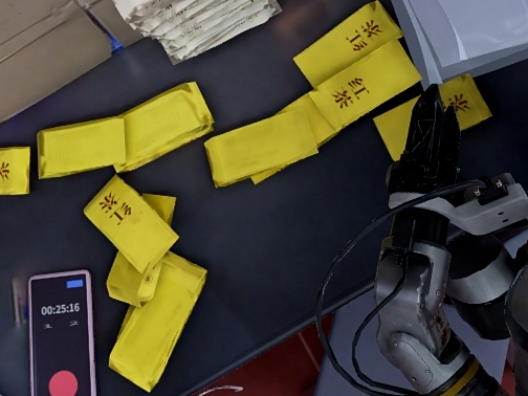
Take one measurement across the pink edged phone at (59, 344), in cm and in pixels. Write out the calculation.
Real size ≈ 7.4 cm
Edges: (30, 346), (94, 343)
Apparent size = sqrt((94 - 30)^2 + (346 - 343)^2) = 64 px
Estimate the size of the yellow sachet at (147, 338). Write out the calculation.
Real size ≈ 11.2 cm
Edges: (128, 379), (176, 282)
Apparent size = sqrt((176 - 128)^2 + (379 - 282)^2) = 108 px
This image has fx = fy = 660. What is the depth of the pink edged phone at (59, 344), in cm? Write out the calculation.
Distance = focal length * real size / apparent size = 660 * 7.4 / 64 = 76.3 cm
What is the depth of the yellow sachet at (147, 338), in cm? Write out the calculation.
Distance = focal length * real size / apparent size = 660 * 11.2 / 108 = 68.4 cm
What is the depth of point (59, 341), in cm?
75.6
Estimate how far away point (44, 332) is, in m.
0.76
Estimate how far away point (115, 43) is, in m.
0.82
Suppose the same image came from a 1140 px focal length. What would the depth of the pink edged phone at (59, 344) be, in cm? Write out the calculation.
Distance = focal length * real size / apparent size = 1140 * 7.4 / 64 = 131.8 cm
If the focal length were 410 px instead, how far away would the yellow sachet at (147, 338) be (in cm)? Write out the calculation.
Distance = focal length * real size / apparent size = 410 * 11.2 / 108 = 42.5 cm
